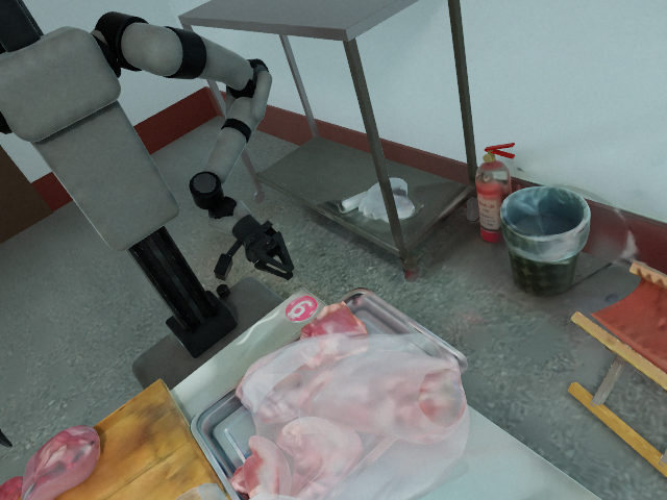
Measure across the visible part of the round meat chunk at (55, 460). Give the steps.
Physical span ≈ 9.9 cm
Edges: (43, 444), (74, 486)
Span in pixels = √((74 − 43)² + (486 − 444)²) = 52 px
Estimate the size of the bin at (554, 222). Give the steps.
Physical span ≈ 32.3 cm
Edges: (545, 186), (545, 295)
Span in pixels = 295 − 186 = 109 px
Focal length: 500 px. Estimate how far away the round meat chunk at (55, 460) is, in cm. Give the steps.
Depth = focal length × physical span ÷ span in pixels = 500 × 9.9 ÷ 52 = 95.2 cm
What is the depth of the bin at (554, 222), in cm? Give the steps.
Depth = focal length × physical span ÷ span in pixels = 500 × 32.3 ÷ 109 = 148.2 cm
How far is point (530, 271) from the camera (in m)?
1.44
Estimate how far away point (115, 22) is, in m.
0.89
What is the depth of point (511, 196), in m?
1.47
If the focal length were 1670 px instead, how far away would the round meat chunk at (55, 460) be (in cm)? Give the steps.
Depth = focal length × physical span ÷ span in pixels = 1670 × 9.9 ÷ 52 = 317.9 cm
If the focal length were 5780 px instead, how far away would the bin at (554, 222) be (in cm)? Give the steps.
Depth = focal length × physical span ÷ span in pixels = 5780 × 32.3 ÷ 109 = 1712.8 cm
